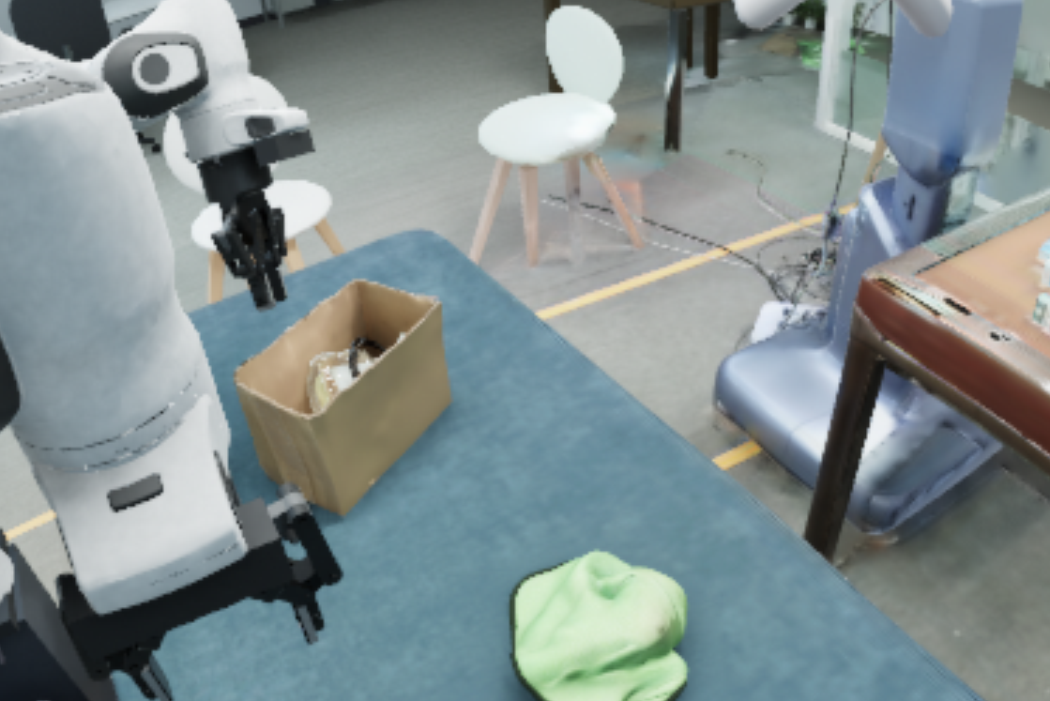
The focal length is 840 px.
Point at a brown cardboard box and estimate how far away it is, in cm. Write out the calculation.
Location: (347, 454)
Endpoints: (263, 469), (436, 297)
Size in pixels = sqrt((436 - 263)**2 + (469 - 297)**2) = 244 px
Actual size ~ 29.1 cm
Depth = focal length * actual size / size in pixels = 840 * 29.1 / 244 = 100.2 cm
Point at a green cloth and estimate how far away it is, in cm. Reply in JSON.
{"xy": [603, 626], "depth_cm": 72.5}
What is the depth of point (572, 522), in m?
0.915
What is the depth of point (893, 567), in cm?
172.8
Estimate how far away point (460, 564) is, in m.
0.881
